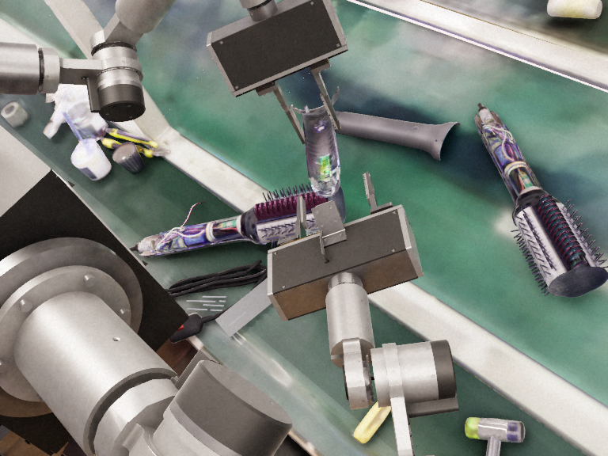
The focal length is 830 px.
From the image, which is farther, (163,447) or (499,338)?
(499,338)

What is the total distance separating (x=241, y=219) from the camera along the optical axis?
1.268m

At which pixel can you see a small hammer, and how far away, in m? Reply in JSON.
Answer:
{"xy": [516, 431], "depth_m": 0.949}

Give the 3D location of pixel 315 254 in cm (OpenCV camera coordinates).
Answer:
(1.2, 2.9, 90.4)

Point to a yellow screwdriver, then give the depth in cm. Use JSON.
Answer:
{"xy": [376, 415], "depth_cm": 103.2}

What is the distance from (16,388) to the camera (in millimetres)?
648

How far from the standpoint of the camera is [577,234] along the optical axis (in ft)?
3.431

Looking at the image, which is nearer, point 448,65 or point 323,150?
point 323,150

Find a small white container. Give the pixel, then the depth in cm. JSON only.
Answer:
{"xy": [96, 165], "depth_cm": 151.8}

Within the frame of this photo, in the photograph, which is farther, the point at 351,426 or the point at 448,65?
the point at 448,65

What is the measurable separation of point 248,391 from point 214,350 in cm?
68.0

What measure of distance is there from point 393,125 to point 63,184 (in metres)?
0.760

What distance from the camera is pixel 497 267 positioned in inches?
44.25

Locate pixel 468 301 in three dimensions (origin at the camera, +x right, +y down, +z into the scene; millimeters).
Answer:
(219, 97, 1111)

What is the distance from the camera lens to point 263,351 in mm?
1179

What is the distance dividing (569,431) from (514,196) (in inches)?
13.59

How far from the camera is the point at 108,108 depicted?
1.112m

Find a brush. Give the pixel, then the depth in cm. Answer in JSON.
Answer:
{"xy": [575, 275], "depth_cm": 99.4}

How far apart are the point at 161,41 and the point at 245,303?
2.504 feet

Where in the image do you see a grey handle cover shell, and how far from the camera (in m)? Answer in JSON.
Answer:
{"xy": [321, 124], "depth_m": 1.174}

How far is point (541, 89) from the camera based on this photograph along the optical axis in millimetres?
1282

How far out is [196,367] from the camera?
0.534 m
